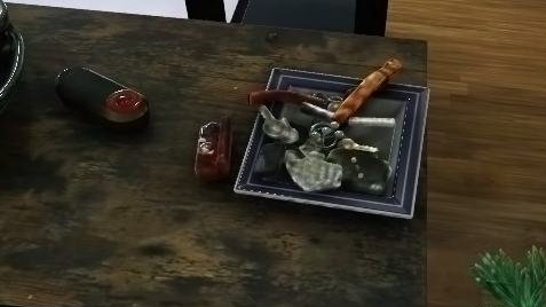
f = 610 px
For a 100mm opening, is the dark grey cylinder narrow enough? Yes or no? yes
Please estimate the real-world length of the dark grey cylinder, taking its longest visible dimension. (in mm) 91mm, roughly.
